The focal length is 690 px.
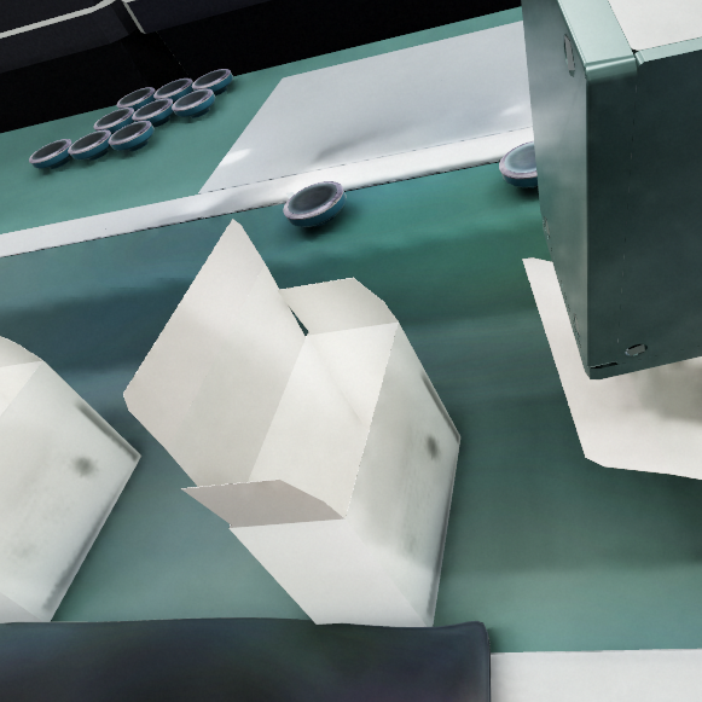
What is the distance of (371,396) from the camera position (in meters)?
0.374

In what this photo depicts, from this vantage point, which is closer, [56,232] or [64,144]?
[56,232]

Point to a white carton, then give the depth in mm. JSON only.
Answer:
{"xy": [300, 417], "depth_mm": 337}

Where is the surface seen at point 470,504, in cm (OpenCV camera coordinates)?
(6.3, 7.5, 35.2)

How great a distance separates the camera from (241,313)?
0.300 metres

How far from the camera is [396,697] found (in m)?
0.295

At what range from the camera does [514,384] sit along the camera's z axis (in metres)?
0.392

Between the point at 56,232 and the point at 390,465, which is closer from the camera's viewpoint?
the point at 390,465

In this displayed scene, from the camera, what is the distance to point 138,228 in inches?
28.97

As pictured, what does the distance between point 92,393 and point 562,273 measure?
0.476 m

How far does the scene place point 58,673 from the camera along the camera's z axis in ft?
1.218

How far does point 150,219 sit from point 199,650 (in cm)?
49.3

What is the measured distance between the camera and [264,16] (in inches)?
38.37

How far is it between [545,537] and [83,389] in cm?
37.7

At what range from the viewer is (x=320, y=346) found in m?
0.354

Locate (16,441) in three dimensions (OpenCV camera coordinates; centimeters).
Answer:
(-16.3, 4.2, 41.4)

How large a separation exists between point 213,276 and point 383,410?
0.087 metres
